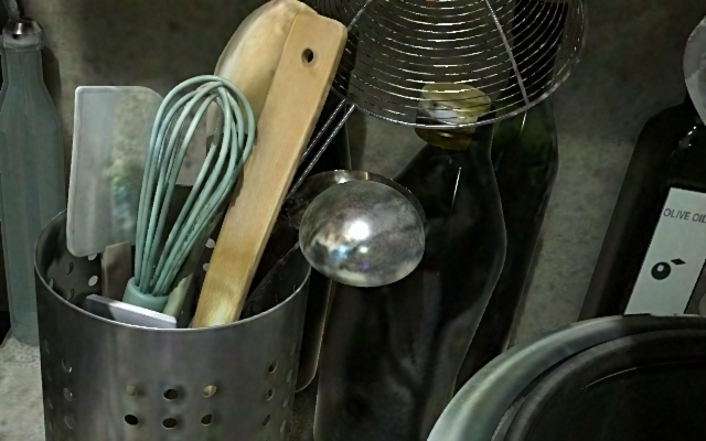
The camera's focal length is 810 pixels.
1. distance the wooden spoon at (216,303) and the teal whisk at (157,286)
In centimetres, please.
3.3 centimetres
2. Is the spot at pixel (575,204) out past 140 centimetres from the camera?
no
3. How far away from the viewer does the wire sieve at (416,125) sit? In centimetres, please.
39.2 centimetres
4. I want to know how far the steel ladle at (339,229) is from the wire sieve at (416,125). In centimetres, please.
7.7 centimetres
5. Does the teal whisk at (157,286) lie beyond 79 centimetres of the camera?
no
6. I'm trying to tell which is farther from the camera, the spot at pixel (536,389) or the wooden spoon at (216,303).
the wooden spoon at (216,303)
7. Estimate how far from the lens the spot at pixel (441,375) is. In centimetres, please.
45.3 centimetres
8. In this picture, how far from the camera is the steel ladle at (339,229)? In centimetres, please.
34.6 centimetres
